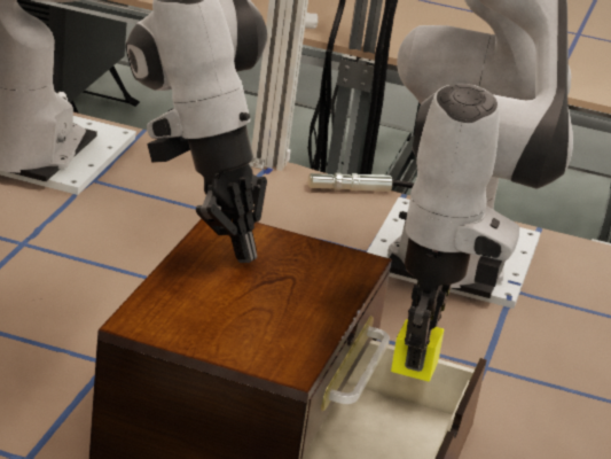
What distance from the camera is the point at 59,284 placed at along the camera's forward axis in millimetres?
2202

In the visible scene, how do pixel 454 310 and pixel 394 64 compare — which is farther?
pixel 394 64

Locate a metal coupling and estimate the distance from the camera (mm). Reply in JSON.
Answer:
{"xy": [318, 183], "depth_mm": 2563}

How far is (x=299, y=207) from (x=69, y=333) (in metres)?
0.563

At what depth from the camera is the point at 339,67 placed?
3192 millimetres

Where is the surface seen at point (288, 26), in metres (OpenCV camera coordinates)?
(-0.029, -0.340, 2.505)

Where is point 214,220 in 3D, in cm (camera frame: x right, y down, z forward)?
(-11.2, -1.1, 183.9)

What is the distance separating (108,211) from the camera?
2416mm

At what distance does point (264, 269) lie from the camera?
6.216 ft

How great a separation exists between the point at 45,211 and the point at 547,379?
33.11 inches

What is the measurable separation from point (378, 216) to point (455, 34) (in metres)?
0.448

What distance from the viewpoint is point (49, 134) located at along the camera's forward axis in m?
2.450

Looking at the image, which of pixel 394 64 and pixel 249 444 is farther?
pixel 394 64

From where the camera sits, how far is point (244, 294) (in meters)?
1.834

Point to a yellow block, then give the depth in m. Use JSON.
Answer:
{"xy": [436, 332], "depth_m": 1.819}

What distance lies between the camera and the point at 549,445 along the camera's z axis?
1.997m

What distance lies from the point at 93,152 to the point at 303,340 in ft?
3.024

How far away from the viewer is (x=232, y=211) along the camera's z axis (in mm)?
1872
